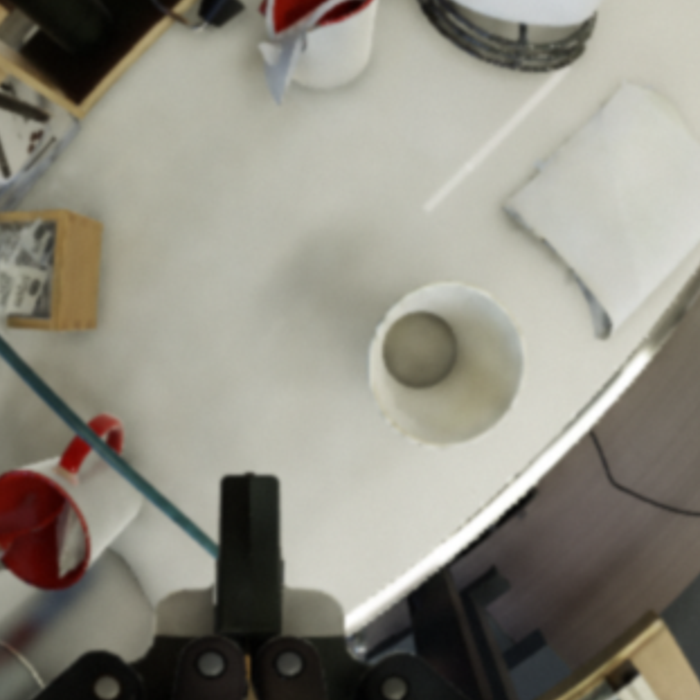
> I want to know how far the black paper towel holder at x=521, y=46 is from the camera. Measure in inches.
13.5 inches
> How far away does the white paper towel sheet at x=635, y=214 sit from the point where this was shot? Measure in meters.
0.375 meters
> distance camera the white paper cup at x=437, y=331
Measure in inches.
15.0 inches
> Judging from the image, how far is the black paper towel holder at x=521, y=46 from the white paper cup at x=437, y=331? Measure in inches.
9.2 inches
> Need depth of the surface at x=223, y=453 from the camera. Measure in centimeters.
39.4 centimeters
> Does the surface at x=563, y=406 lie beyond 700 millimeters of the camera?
No
